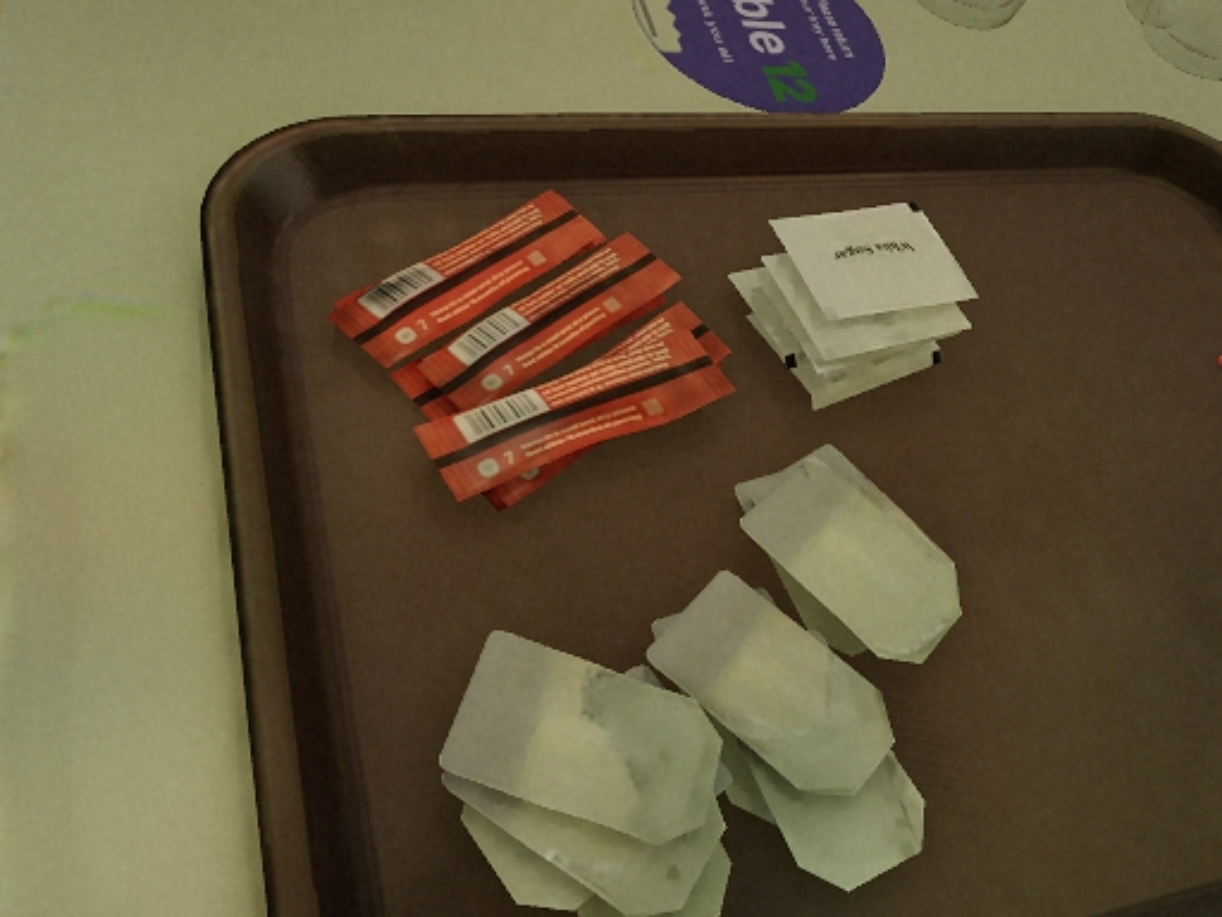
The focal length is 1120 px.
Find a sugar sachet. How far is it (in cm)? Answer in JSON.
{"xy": [872, 278], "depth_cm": 35.1}
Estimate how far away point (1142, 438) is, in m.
0.388
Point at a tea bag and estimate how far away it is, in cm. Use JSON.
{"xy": [535, 748], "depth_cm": 25.5}
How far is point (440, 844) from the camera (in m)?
0.261
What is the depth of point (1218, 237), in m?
0.464
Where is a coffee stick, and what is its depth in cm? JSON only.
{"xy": [466, 366], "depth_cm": 33.0}
